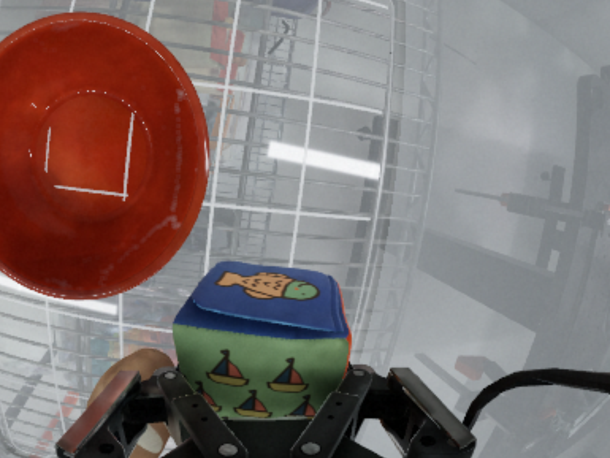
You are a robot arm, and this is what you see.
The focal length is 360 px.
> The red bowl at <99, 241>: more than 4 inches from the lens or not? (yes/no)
Yes.
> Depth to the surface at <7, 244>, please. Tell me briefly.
Around 6.3 inches.
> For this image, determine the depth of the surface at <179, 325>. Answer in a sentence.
The surface at <179, 325> sits about 5.7 inches away.
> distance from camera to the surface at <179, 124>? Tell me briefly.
Somewhere near 7.3 inches.
